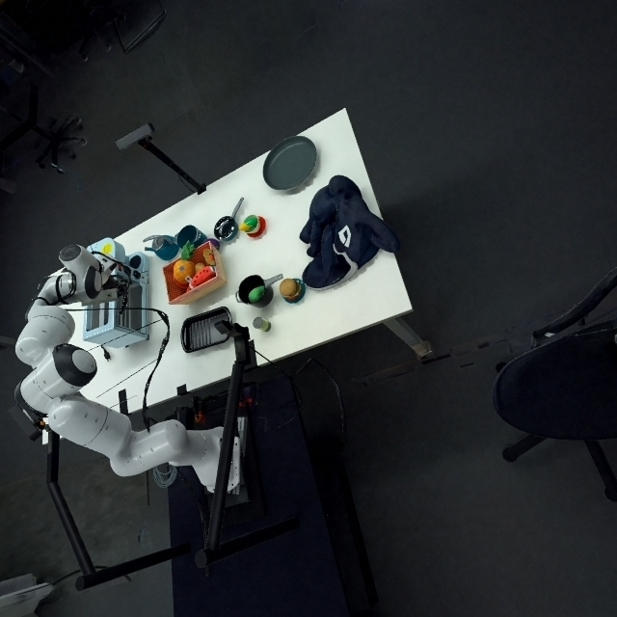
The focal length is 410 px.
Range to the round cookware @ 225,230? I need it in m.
approx. 1.76 meters
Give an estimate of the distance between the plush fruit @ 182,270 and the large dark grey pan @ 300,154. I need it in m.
approx. 0.68 meters
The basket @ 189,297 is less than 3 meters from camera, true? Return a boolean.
true
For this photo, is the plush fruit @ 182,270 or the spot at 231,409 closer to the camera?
the spot at 231,409
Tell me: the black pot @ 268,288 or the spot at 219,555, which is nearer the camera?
the spot at 219,555
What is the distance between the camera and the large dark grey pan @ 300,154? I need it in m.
approx. 1.72 meters
